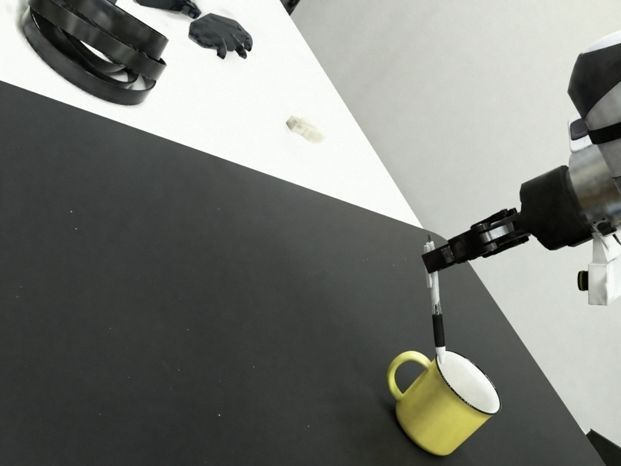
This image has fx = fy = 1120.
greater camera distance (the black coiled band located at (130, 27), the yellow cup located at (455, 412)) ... The black coiled band.
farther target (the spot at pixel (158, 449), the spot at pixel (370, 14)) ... The spot at pixel (370, 14).
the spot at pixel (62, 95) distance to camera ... 1.43 m.
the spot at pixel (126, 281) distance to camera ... 1.16 m.
